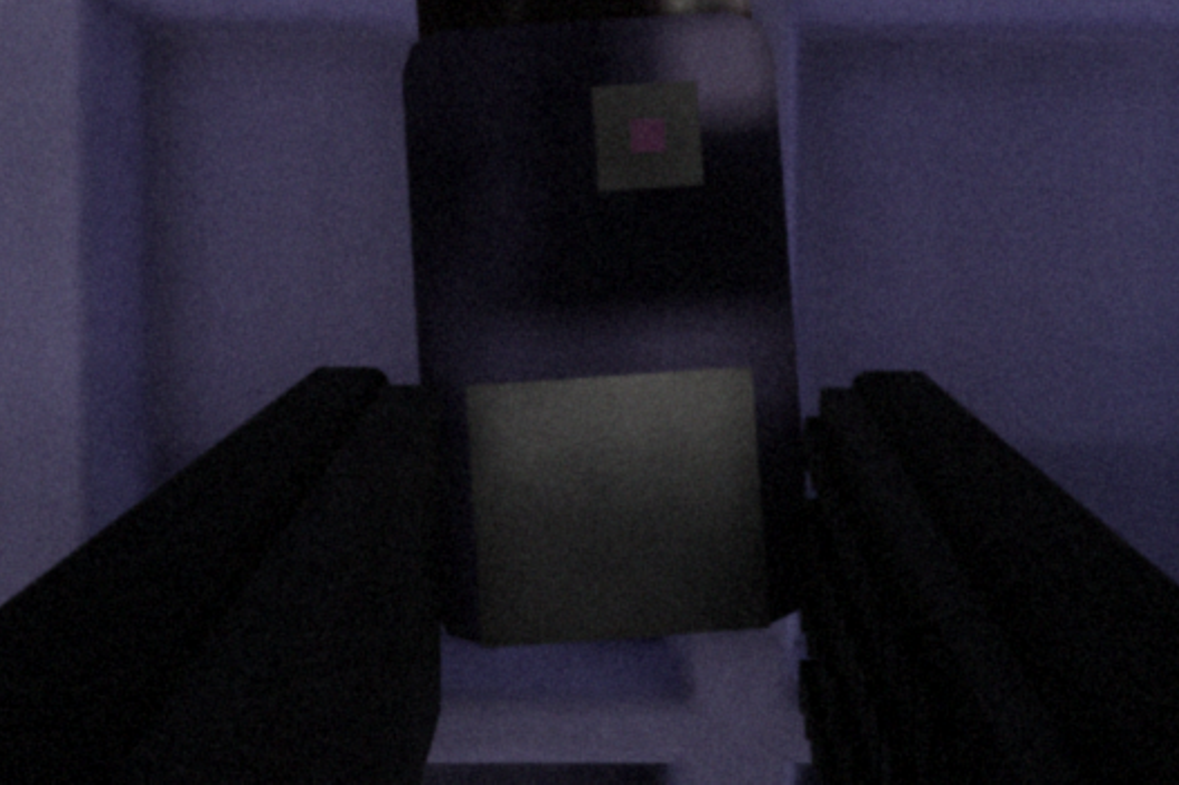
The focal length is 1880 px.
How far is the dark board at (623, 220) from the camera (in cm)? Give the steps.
Actual size ≈ 2.2 cm
Edge pixels: (412, 236), (784, 209)
Apparent size = √((784 − 412)² + (236 − 209)²) = 373 px
Depth = focal length × actual size / apparent size = 1880 × 2.2 / 373 = 11.1 cm
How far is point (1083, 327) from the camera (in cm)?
15.9
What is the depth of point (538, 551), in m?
0.11
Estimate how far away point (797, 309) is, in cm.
15.7
